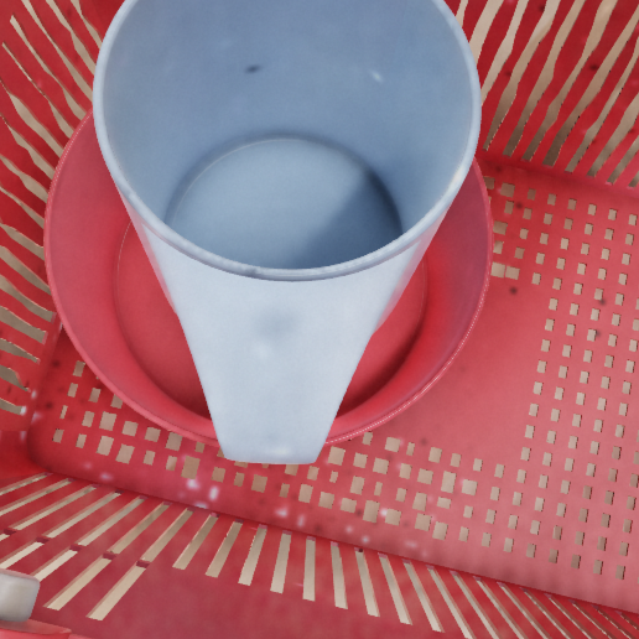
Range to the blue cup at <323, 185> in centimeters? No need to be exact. 29 centimetres.
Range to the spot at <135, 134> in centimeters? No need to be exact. 23 centimetres.
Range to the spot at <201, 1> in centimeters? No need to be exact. 21 centimetres.
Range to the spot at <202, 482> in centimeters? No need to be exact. 28 centimetres.
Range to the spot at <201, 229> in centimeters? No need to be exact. 29 centimetres.
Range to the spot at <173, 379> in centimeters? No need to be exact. 28 centimetres.
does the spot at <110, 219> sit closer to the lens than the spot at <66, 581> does No.
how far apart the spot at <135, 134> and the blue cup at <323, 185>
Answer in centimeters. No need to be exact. 8 centimetres.
